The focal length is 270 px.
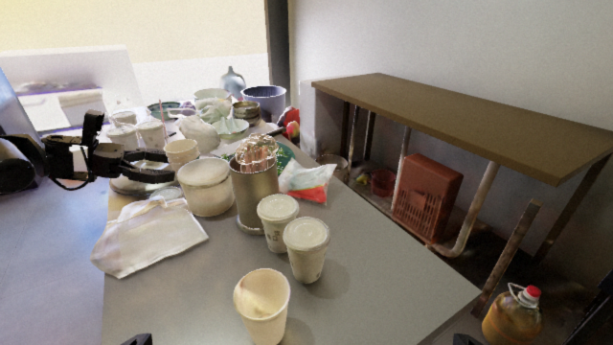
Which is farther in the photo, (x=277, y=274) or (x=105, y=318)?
(x=105, y=318)

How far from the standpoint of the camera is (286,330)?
0.43 metres

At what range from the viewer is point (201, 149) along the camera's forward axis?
0.93 m

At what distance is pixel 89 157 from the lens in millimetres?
627

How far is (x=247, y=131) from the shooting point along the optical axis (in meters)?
1.11

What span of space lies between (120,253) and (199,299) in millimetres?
213

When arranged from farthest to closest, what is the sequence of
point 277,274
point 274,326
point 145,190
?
point 145,190
point 277,274
point 274,326

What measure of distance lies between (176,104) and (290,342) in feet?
3.89

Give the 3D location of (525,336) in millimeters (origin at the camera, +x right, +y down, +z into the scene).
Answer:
(822, 617, 1016)

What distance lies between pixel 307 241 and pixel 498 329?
1.11 metres

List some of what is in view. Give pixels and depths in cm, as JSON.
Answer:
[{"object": "large white lidded container", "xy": [214, 206], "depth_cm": 64.3}, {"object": "white bag", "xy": [149, 238], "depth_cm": 57.8}, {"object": "white lidded paper cup", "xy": [301, 269], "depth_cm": 47.3}]

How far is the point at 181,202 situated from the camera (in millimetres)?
686

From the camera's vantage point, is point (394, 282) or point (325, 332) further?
point (394, 282)

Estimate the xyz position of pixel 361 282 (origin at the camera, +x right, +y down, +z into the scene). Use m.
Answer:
(0.102, 0.204, 0.503)

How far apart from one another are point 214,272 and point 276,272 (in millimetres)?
180

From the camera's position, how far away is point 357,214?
2.193 ft

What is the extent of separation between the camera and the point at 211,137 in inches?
35.79

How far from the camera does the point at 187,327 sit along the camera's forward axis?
0.43m
